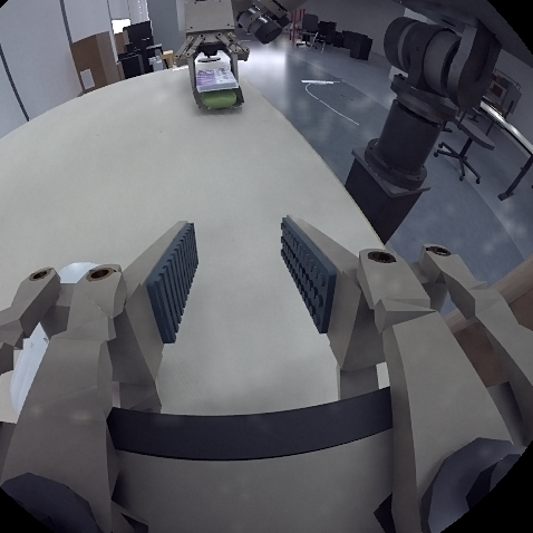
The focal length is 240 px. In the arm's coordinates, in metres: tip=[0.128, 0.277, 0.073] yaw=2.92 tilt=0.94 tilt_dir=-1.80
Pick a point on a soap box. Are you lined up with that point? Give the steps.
Soap box: at (222, 74)
Spot straight below the gripper: (240, 287)
Offset right in the picture ~ -0.009 m
Offset up in the picture ~ 0.328 m
Picture right, in the arm's axes = (cos(yaw), sin(yaw)) = (cos(2.92), sin(2.92)) = (-0.976, 0.220)
Picture up, in the arm's axes = (-sin(yaw), cos(yaw)) = (-0.220, -0.976)
Move = offset right * picture right + offset up * picture up = -0.009 * (-0.976, 0.220) + 0.328 * (-0.220, -0.976) = (-0.063, -0.322) m
Goal = tip + move = (0.128, 0.277) + (-0.063, -0.322) = (0.065, -0.045) m
Length of the move = sqrt((-0.063)**2 + (-0.322)**2) = 0.328 m
Lined up (within 0.02 m)? 0.328 >= 0.02, so no
